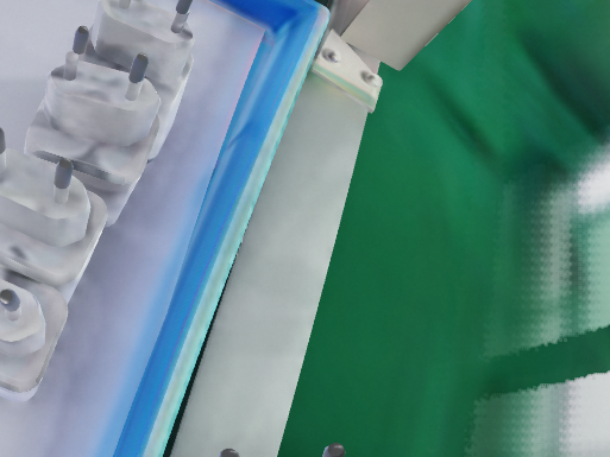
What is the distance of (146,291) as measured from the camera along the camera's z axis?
0.631 ft

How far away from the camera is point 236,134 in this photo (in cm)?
23.6

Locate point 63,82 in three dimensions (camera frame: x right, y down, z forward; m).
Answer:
(-0.066, -0.042, 0.143)

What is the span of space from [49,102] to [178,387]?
0.315 ft

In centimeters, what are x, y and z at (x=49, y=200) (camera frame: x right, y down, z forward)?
(-6.3, -0.8, 12.8)

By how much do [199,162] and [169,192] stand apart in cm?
1.9

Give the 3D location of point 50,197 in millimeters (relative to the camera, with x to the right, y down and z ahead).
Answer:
(-62, -9, 128)

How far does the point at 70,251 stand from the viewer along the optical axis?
0.146m

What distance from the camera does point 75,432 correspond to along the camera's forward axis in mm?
164

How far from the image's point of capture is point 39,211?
12.6 cm

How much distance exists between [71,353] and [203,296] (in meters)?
0.050

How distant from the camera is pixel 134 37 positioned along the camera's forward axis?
162mm

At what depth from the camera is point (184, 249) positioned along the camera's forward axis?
20.3 centimetres

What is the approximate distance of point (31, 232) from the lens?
0.137 meters

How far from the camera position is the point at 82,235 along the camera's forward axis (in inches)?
5.71
